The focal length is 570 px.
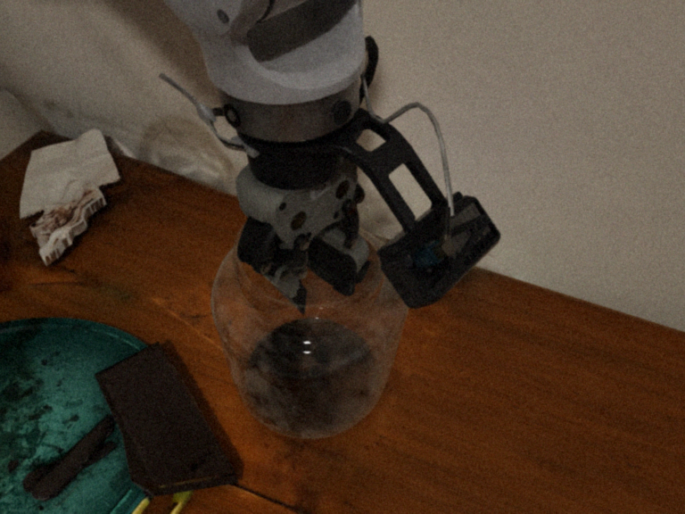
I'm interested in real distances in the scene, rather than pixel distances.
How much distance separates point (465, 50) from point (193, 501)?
42.5 centimetres

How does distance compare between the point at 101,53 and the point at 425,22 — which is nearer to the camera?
the point at 425,22

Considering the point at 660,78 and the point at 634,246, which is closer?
the point at 660,78

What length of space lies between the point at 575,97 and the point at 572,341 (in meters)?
0.23

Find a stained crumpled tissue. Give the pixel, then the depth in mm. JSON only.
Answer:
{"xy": [66, 217], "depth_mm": 612}

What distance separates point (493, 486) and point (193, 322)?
306 mm

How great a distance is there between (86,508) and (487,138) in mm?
454

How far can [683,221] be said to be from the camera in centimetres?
50.8

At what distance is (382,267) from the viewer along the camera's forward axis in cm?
30.4

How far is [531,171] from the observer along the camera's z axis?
0.54 meters

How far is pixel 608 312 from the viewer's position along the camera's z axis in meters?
0.57

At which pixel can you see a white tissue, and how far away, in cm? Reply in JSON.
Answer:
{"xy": [54, 166], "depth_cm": 67.8}

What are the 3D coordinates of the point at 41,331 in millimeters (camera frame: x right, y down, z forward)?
(-275, 68, 526)

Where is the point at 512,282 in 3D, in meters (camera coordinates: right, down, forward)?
(0.181, 0.027, 0.595)

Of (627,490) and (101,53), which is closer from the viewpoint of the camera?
(627,490)

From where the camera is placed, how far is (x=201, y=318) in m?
0.55

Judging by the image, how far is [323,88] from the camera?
0.877 ft

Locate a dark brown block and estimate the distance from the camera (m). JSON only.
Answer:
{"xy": [148, 379], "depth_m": 0.473}

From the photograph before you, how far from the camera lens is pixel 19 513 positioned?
0.42 metres

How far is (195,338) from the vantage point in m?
0.54
